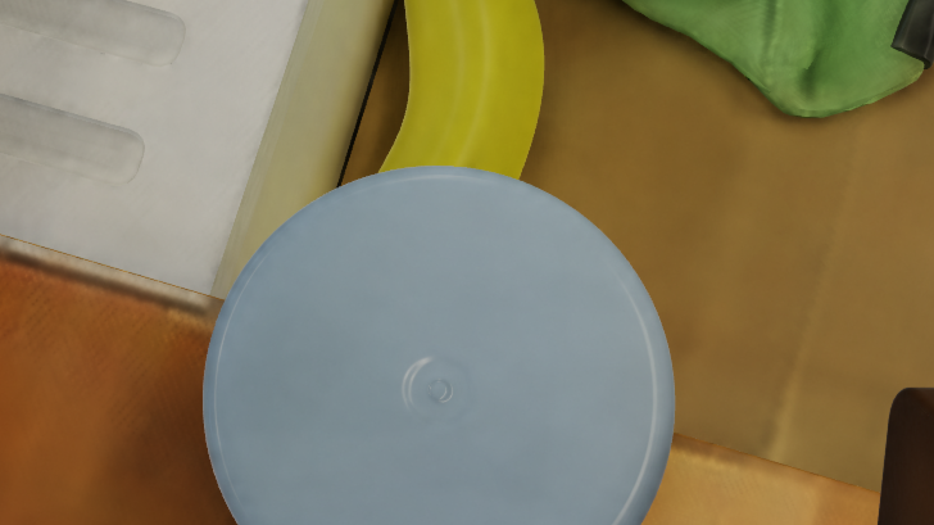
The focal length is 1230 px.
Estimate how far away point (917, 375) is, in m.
0.247
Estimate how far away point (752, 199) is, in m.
0.259
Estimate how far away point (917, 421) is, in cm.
7.3
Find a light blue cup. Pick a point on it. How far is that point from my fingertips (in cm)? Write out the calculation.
Where the fingertips would meet: at (415, 512), depth ≈ 8.5 cm
Light blue cup: at (454, 357), depth ≈ 9.8 cm
Forward = object depth - fingertip depth = 9.8 - 8.5 = 1.3 cm
Right of the fingertips ≈ 0.3 cm
Down from the fingertips ≈ -1.0 cm
Total distance = sqrt(forward^2 + right^2 + down^2) = sqrt(1.3^2 + 0.3^2 + (-1.0)^2) = 1.7 cm
